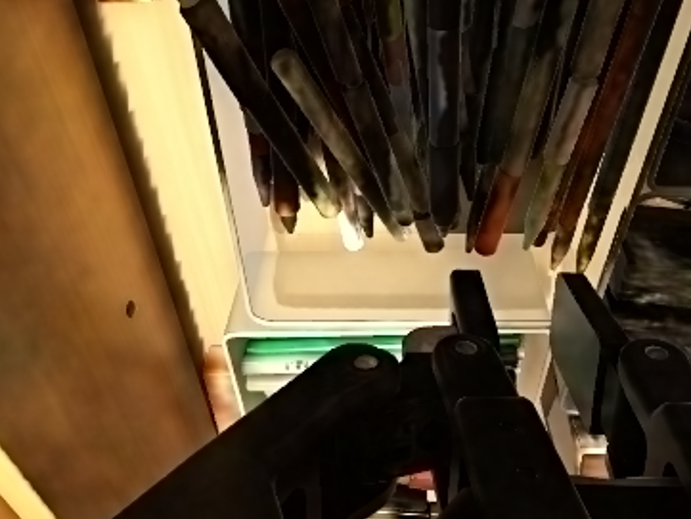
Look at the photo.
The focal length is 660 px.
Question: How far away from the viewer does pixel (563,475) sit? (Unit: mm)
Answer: Approx. 84 millimeters.

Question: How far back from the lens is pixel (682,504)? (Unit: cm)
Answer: Approx. 8.9 centimeters.

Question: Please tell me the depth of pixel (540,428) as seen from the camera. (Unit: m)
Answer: Approx. 0.093 meters.

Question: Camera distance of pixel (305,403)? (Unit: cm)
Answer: Approx. 10.7 centimeters.

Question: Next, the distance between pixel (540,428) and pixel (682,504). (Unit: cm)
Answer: Approx. 2.0 centimeters.

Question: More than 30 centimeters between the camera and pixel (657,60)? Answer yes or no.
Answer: No.

